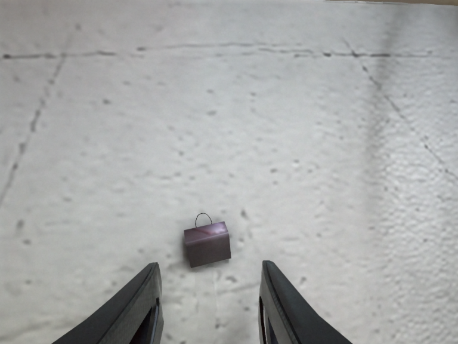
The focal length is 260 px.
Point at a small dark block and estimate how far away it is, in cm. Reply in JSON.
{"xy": [202, 240], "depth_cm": 11.0}
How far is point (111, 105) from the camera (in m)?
0.118
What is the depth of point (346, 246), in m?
0.133
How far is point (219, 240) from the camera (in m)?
0.112
